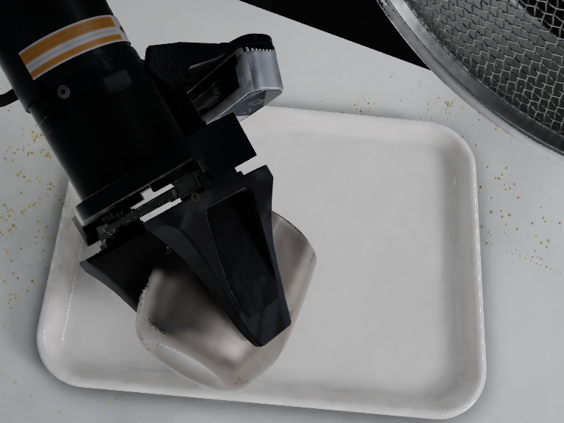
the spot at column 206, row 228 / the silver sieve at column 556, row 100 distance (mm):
134
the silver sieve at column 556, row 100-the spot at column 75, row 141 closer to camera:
silver sieve at column 556, row 100
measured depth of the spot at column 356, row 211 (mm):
442
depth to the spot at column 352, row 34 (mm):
955
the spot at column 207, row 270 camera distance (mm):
275
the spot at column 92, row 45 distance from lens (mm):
290
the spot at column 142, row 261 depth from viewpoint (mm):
356
